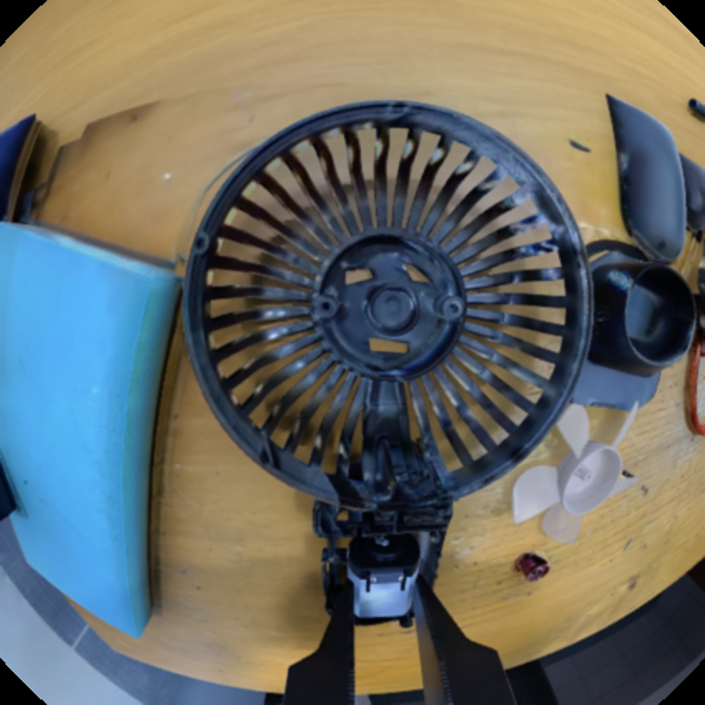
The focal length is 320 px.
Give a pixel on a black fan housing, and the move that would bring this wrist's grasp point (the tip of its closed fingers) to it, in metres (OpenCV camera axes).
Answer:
(419,506), offset (0.005, -0.035, -0.019)

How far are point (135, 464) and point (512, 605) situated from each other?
16.1 cm

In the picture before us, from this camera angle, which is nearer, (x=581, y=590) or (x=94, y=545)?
(x=94, y=545)

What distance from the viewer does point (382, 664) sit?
112 millimetres

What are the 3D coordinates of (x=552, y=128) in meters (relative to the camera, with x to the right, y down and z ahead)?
(0.060, -0.067, 0.067)

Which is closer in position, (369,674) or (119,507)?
(119,507)

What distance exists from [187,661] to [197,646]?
4.0 centimetres

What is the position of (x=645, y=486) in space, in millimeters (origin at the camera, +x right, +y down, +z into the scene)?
(129, 59, 91)

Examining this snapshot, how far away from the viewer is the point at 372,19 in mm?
60

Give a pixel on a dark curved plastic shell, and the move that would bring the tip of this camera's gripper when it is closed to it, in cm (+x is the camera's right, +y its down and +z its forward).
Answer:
(650, 209), offset (8.5, -11.0, -1.5)

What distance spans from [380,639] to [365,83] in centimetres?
20.9

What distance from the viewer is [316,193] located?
0.065m

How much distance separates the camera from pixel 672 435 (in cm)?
8.7

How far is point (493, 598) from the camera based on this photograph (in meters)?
0.100

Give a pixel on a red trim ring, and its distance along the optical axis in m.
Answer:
(701, 431), 0.081 m

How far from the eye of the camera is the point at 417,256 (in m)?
0.073

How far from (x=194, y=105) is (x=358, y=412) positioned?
0.100m

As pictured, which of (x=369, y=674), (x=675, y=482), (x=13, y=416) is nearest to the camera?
(x=13, y=416)

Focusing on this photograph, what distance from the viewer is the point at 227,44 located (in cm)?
6.2

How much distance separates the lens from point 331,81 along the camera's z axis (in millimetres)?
66
